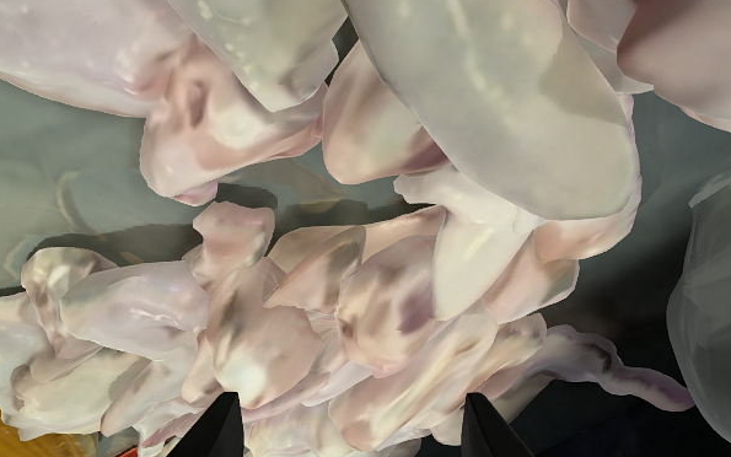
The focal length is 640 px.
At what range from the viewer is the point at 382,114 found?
0.168 meters

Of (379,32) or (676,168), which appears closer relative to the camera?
(379,32)

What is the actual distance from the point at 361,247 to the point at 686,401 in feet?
0.780

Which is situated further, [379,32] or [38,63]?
[38,63]

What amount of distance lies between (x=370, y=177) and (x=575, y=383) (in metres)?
0.377

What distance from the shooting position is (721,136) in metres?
0.288

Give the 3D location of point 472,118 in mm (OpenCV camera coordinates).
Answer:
(21, -22, 129)

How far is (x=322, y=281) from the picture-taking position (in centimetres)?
26.1

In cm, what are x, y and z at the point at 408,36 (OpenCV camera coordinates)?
(0.9, -3.8, 12.9)

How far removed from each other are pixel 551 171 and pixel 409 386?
0.633 ft

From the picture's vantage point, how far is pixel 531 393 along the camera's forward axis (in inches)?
16.74

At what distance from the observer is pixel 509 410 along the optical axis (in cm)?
42.1

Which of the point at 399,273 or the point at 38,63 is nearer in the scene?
the point at 38,63

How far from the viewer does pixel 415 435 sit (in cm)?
43.4

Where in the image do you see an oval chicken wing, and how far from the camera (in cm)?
[488,65], 12.6 cm

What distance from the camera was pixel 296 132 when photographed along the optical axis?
20.2 cm

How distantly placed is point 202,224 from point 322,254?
0.048 m

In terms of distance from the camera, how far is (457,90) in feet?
0.419
